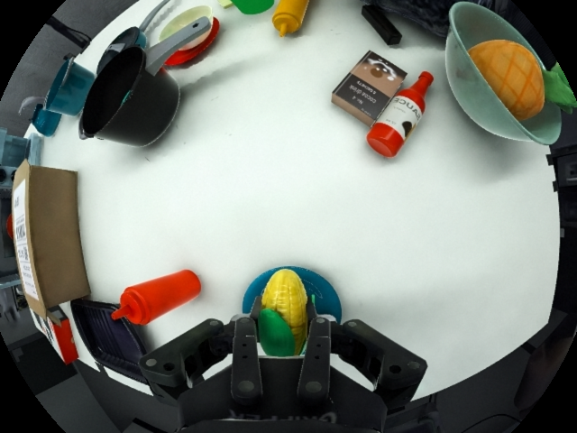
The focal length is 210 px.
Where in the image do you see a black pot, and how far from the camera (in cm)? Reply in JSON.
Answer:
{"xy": [154, 89], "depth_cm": 16.3}

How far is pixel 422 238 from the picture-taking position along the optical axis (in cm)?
18.4

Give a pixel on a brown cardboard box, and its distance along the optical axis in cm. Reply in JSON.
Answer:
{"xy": [46, 222], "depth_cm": 18.6}

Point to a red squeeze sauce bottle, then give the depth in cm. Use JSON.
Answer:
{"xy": [148, 308], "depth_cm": 13.4}

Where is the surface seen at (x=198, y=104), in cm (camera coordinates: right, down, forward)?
(-10.6, -13.3, 21.5)

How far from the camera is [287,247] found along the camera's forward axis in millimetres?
205

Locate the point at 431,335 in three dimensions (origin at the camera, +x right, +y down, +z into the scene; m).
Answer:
(0.167, 0.138, 0.184)

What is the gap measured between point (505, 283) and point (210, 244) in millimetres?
373

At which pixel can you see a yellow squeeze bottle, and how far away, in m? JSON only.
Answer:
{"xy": [284, 16], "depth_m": 0.164}

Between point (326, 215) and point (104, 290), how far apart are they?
37.7 cm

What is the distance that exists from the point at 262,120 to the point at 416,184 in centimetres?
16.8

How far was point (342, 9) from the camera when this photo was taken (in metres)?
0.184

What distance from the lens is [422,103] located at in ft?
0.494

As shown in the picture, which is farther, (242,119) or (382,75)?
(242,119)

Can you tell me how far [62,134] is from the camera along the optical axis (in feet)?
0.907

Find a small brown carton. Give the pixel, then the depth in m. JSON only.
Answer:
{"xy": [364, 93], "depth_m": 0.169}

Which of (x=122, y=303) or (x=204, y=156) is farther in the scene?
(x=204, y=156)

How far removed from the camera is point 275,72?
0.657 ft

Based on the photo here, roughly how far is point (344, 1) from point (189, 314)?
46.7 cm

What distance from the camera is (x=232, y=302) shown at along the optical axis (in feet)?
0.708

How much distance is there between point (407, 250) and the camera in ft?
0.614

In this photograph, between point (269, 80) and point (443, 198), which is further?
point (269, 80)
